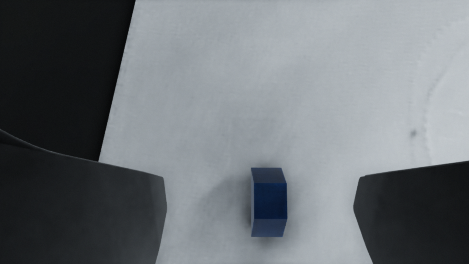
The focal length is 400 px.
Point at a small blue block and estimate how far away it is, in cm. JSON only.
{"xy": [271, 179], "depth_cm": 11.4}
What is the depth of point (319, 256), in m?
0.133
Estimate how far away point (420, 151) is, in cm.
14.0
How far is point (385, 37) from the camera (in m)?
0.147
